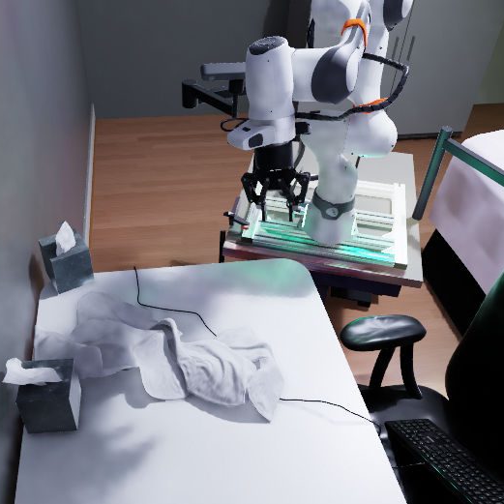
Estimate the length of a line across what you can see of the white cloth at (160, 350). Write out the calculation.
Actual size ≈ 20.7 cm
Opposite edges: (150, 396), (168, 318)
Apparent size = sqrt((168 - 150)^2 + (396 - 318)^2) = 80 px
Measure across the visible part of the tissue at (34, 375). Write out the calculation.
Actual size ≈ 12.2 cm
Opposite edges: (6, 369), (60, 381)
Apparent size = sqrt((60 - 6)^2 + (381 - 369)^2) = 55 px
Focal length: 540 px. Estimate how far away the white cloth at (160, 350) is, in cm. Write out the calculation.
Distance from the camera = focal length * actual size / apparent size = 540 * 20.7 / 80 = 139.7 cm
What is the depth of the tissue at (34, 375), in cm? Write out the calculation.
Distance from the camera = focal length * actual size / apparent size = 540 * 12.2 / 55 = 119.8 cm
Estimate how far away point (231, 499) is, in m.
1.109
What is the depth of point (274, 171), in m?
1.089
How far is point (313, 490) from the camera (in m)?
1.125
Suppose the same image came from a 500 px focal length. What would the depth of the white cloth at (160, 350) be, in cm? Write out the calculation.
Distance from the camera = focal length * actual size / apparent size = 500 * 20.7 / 80 = 129.4 cm
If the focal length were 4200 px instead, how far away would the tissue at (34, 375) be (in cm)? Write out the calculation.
Distance from the camera = focal length * actual size / apparent size = 4200 * 12.2 / 55 = 931.6 cm
